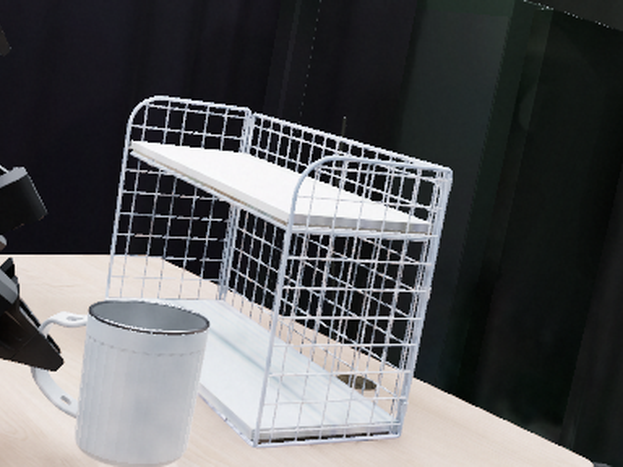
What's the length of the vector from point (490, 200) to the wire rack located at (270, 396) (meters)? Around 1.655 meters
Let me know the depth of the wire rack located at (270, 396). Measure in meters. Around 0.905 meters
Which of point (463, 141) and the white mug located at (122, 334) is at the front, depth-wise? The white mug located at (122, 334)
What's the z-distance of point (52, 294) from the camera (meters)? Around 1.181 meters
